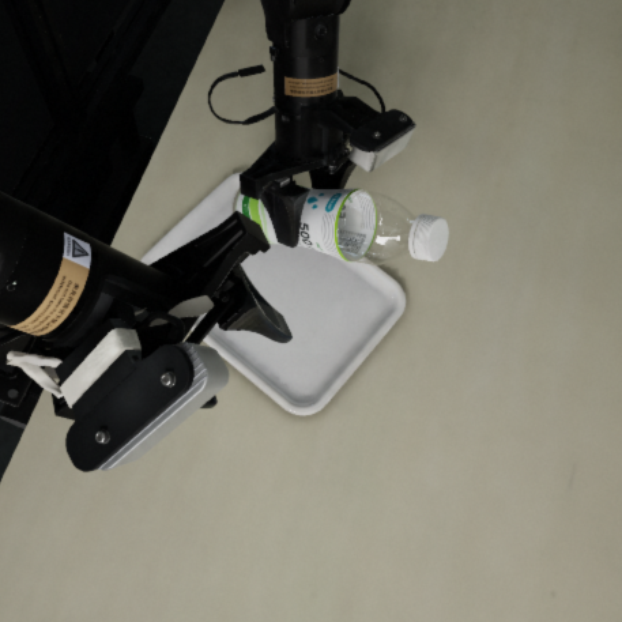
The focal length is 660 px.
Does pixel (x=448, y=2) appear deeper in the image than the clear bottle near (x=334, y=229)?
yes
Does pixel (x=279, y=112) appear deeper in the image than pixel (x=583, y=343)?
no
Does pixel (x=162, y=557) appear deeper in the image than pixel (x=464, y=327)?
no
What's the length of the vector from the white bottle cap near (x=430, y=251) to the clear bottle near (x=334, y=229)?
91 mm
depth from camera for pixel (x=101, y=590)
623 mm
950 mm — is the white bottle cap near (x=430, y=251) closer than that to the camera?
yes
